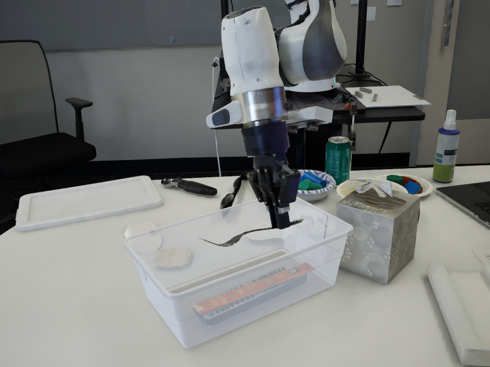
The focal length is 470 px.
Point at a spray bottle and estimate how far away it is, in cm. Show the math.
Position in the image: (447, 162)
Edges: (442, 183), (450, 123)
Size in the image = sqrt((450 - 442)^2 + (183 - 123)^2) = 61 px
True size ≈ 15.6 cm
Distance from the camera = focal length * true size / size in the image = 470 * 15.6 / 61 = 120.2 cm
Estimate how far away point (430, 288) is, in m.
0.806
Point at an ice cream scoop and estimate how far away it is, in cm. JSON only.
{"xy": [201, 187], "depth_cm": 120.0}
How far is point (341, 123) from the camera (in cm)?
130.3
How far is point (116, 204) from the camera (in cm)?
115.9
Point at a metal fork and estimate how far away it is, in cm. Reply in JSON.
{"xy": [228, 243], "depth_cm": 74.9}
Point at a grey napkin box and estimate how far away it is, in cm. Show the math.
Position in the image: (394, 217)
Edges: (368, 278), (381, 182)
Size in the image = sqrt((381 - 368)^2 + (278 - 182)^2) = 97 px
True size ≈ 17.4 cm
Distance from the camera = focal length * true size / size in the image = 470 * 17.4 / 97 = 84.3 cm
